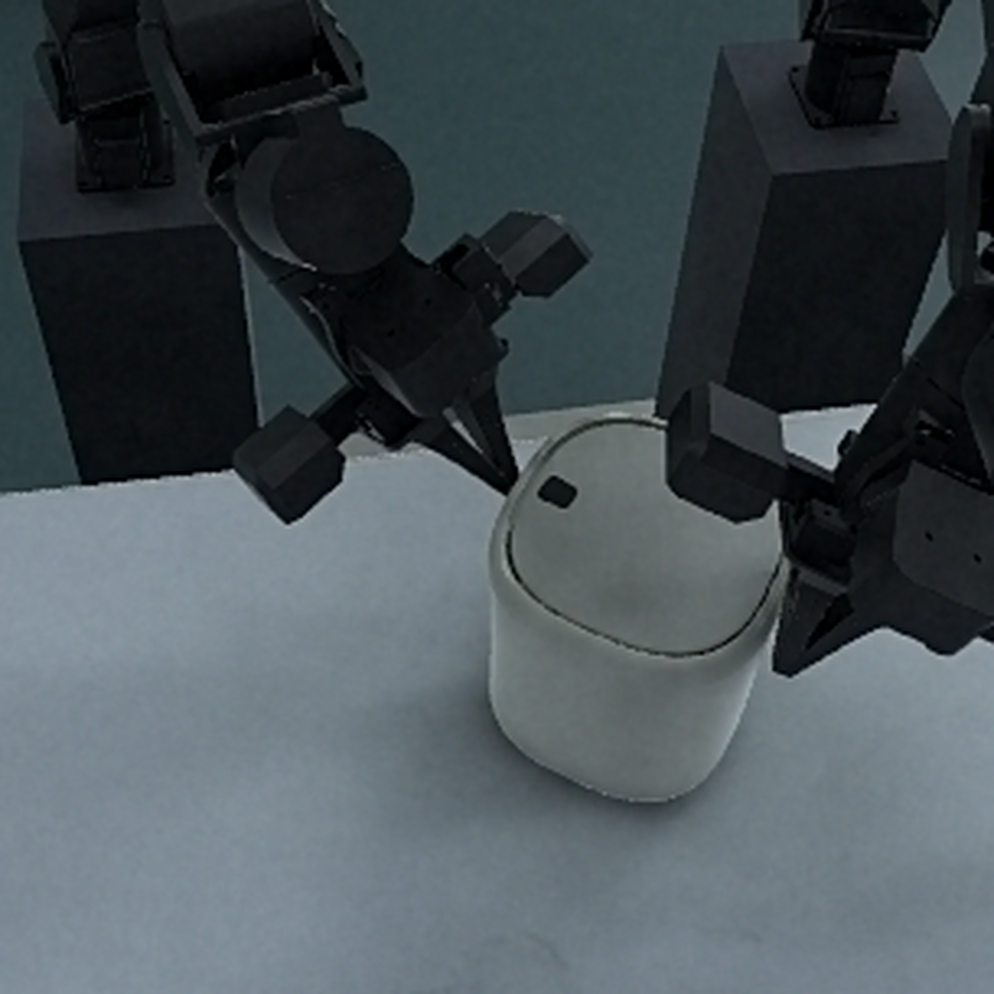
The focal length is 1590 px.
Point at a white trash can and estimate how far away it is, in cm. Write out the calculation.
Position in the image: (679, 754)
Endpoints: (489, 685), (736, 726)
Apparent span = sqrt((736 - 489)^2 + (726 - 685)^2) = 250 px
Physical span ≈ 11.8 cm
Distance = focal length * physical span / apparent span = 1590 * 11.8 / 250 = 75.0 cm
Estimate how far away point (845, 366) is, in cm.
124.2
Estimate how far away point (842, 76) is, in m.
1.07
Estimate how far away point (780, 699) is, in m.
0.81
